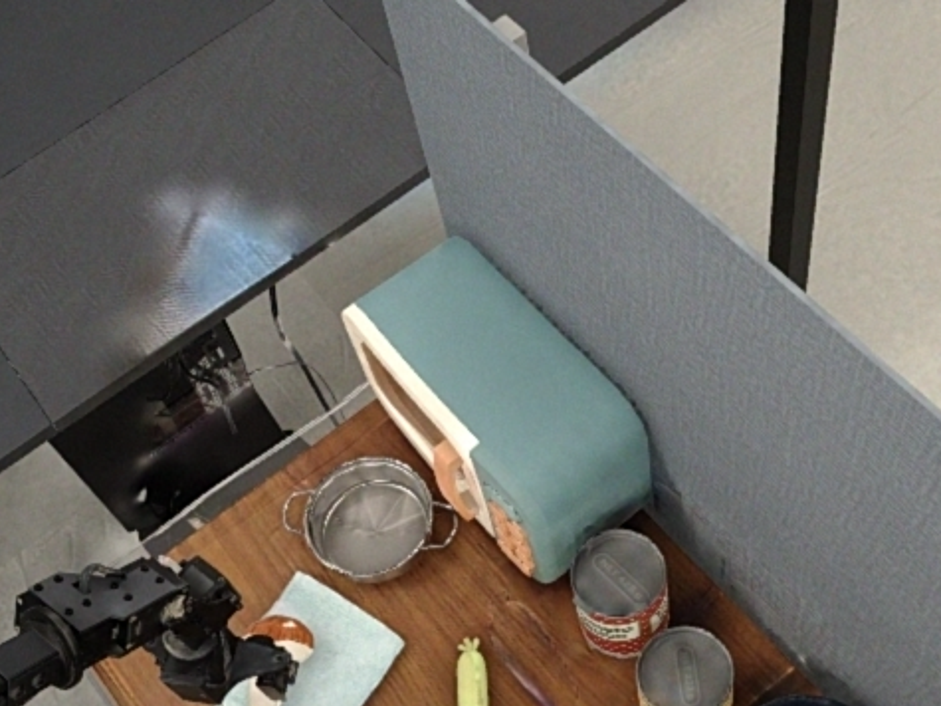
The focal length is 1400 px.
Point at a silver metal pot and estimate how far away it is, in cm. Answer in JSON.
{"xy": [367, 528], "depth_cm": 110.3}
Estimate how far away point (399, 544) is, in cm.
109.3
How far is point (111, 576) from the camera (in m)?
0.81
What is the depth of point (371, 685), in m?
1.03
